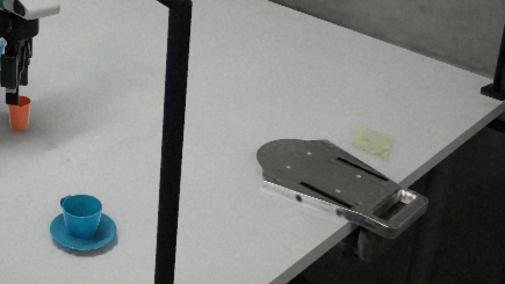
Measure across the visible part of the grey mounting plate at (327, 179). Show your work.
Real size ≈ 27.6 cm
Opposite edges: (256, 151), (402, 237)
Size in pixels = √((402 - 256)² + (237 - 151)²) = 169 px
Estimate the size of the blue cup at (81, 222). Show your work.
Real size ≈ 6.6 cm
Opposite edges: (81, 194), (81, 238)
Size in pixels = 238 - 194 = 44 px
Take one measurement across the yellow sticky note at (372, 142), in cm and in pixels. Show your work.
Real size ≈ 6.9 cm
Opposite edges: (353, 136), (391, 148)
Size in pixels = √((391 - 353)² + (148 - 136)²) = 40 px
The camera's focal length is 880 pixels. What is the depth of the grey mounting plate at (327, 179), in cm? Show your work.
Depth = focal length · real size / size in pixels = 880 · 27.6 / 169 = 143.7 cm
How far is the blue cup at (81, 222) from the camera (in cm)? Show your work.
Depth = focal length · real size / size in pixels = 880 · 6.6 / 44 = 132.0 cm
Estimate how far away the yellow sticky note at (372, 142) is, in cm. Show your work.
Depth = focal length · real size / size in pixels = 880 · 6.9 / 40 = 151.8 cm
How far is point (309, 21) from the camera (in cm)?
212.1
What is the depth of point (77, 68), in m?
1.82
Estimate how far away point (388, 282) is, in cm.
218.9
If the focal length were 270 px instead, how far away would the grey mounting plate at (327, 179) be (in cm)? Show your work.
Depth = focal length · real size / size in pixels = 270 · 27.6 / 169 = 44.1 cm
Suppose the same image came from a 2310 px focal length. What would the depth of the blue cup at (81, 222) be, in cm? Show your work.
Depth = focal length · real size / size in pixels = 2310 · 6.6 / 44 = 346.5 cm
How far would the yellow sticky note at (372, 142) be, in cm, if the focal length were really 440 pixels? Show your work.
Depth = focal length · real size / size in pixels = 440 · 6.9 / 40 = 75.9 cm
